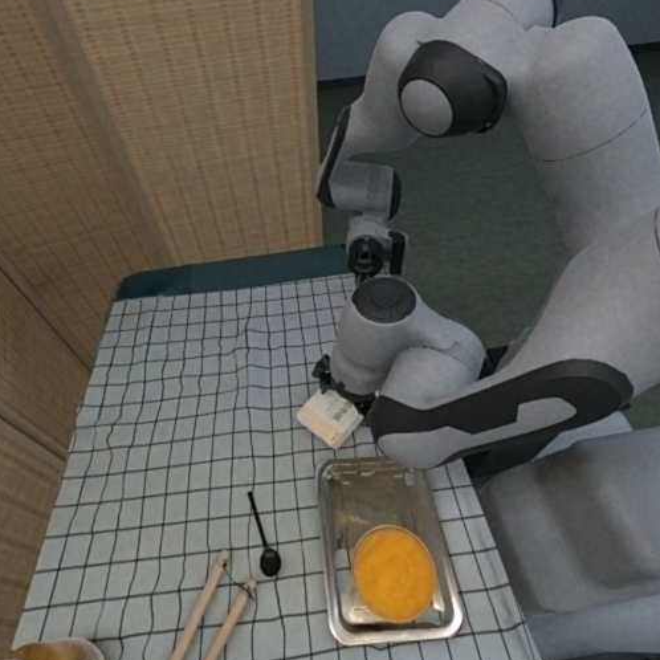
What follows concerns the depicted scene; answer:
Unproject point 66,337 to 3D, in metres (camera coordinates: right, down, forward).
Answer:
(-0.887, 0.022, 1.284)

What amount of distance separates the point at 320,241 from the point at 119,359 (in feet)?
2.871

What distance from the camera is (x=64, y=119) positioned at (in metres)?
0.939

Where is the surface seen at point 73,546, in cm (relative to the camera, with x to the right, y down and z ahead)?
(-42.1, 35.2, 63.7)

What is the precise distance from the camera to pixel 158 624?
57.7cm

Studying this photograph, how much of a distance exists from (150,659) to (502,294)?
1.855 meters

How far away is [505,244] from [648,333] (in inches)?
81.75

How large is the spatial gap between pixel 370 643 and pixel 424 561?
0.420 ft

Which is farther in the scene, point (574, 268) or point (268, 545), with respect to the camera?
point (268, 545)

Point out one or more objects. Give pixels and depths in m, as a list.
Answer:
- black spoon [265,566]: 0.618 m

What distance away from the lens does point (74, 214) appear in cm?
108.2

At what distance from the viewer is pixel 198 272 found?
3.374 feet

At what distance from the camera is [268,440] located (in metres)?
0.745

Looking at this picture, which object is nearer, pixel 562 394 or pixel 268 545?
pixel 562 394

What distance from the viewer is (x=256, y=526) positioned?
656 mm

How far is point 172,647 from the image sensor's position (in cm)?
56.2

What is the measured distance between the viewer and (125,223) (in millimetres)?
1204

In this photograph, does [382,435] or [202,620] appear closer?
[382,435]
